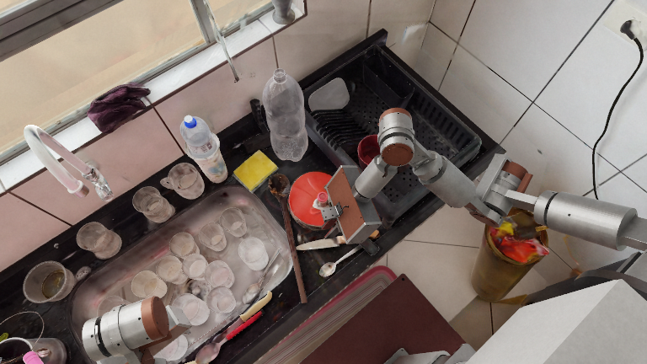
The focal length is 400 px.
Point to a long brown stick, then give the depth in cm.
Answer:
(284, 188), 115.8 cm

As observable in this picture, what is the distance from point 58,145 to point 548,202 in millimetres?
995

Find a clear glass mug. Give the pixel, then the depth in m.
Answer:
(179, 180), 1.133 m

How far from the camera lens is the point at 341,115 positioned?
1.22 m

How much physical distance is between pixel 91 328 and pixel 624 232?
2.923ft

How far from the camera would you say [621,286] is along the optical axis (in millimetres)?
456

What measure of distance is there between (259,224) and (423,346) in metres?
0.80

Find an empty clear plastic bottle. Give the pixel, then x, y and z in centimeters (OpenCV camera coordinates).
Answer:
[290,121], at (-8.2, -14.8, 98.0)

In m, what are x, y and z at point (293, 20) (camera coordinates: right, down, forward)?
(-0.076, -0.409, 1.008)

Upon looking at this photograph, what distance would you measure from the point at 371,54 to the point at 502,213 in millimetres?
642

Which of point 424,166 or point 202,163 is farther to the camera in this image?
point 202,163

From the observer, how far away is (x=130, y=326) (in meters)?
0.58

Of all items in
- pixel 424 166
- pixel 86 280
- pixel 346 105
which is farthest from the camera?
pixel 346 105

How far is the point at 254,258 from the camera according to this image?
114.1cm

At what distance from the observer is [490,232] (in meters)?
1.47

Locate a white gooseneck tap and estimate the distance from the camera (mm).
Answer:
[77,187], 663 mm

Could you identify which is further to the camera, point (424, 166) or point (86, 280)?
point (86, 280)

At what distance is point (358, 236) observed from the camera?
83.5 cm

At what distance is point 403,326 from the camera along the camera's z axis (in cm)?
153.2

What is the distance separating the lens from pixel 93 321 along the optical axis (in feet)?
1.95

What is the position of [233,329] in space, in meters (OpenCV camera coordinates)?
(-0.224, 0.367, 0.993)
